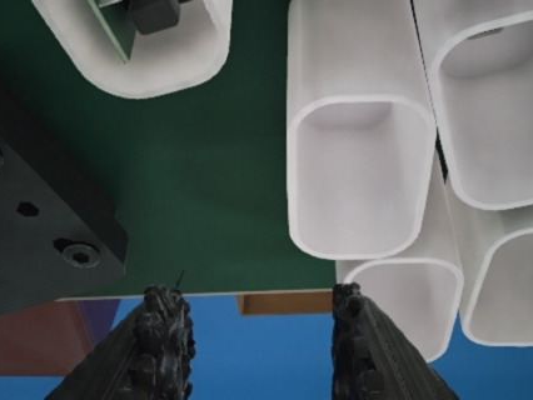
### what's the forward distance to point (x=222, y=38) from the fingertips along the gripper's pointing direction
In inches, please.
1.8 in

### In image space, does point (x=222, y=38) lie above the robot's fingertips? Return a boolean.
true

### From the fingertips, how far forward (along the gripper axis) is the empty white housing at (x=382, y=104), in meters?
0.099 m

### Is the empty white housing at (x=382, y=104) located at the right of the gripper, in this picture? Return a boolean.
true

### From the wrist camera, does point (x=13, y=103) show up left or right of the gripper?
left

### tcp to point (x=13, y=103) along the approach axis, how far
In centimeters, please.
9.9 cm

